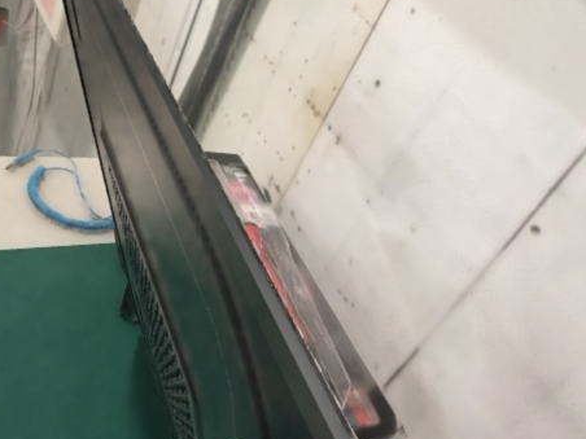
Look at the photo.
From this vantage point, how far off is the black vented panel @ column 293, row 433? Round it. -> I'd say 9 centimetres.
What distance is point column 30, row 371 from the camera at? Round it. -> It's roughly 48 centimetres from the lens.
I need the actual distance from point column 81, row 193 to the black vented panel @ column 293, row 433, not the on-screen one. Round it. -> Looks like 62 centimetres.
Which is the closer of the two, point column 81, row 193 or point column 189, row 319? -> I'd say point column 189, row 319.
For the log: distance between point column 189, row 319 and point column 26, row 380? Round it. -> roughly 37 centimetres
Guess how far point column 26, row 380 is from the lens. Round it. -> Around 47 centimetres.
how far away is point column 81, row 368 from the camera in this shot
Round it. -> Approximately 50 centimetres.
What's the distance to point column 284, row 408 from the camera position? Round it. -> It's roughly 9 centimetres from the lens.
